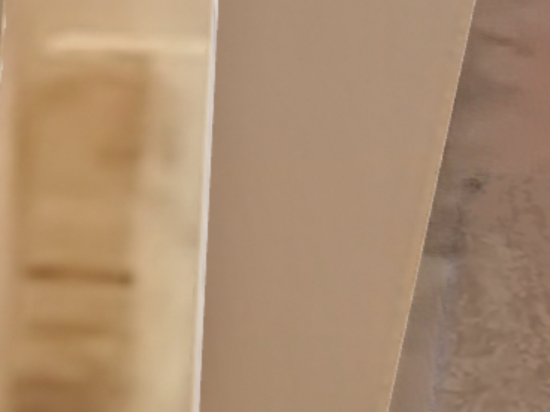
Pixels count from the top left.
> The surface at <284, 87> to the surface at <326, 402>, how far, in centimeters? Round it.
4 cm
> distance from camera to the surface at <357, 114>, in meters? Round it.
0.15 m
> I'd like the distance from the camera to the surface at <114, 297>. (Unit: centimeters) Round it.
8 cm
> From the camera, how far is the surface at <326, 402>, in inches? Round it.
5 in
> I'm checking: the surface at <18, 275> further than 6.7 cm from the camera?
yep
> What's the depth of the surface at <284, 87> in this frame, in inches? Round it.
6 in
